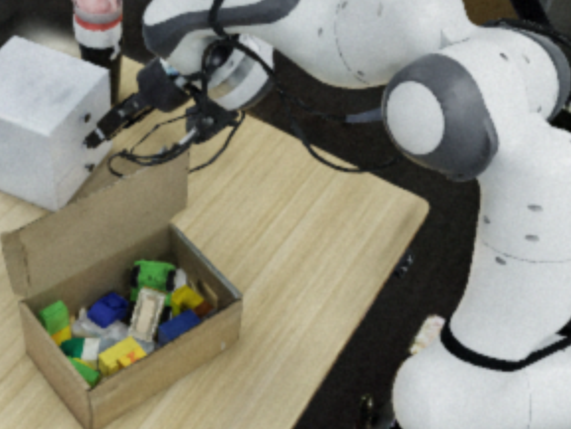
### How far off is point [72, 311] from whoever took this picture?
about 119.2 cm

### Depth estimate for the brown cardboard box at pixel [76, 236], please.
about 109.1 cm

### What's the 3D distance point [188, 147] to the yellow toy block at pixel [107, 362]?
about 28.0 cm

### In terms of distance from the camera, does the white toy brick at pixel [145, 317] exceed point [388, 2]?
yes

